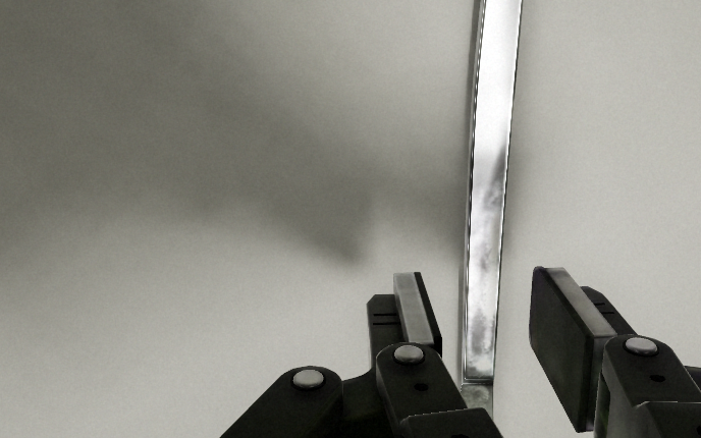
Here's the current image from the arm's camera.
Report the depth value at point (604, 426). (Unit: mm) Answer: 122
Which is the far one, the silver knife located at (477, 356) or point (549, 342)? Answer: silver knife located at (477, 356)
Check whether point (492, 268) lies at a greater depth than point (303, 402). Reply YES or NO. Answer: YES
Camera-to-point (600, 403) range? (Unit: mm) Answer: 122
need distance point (600, 403) to the silver knife located at (477, 356)
(Unit: mm) Answer: 78
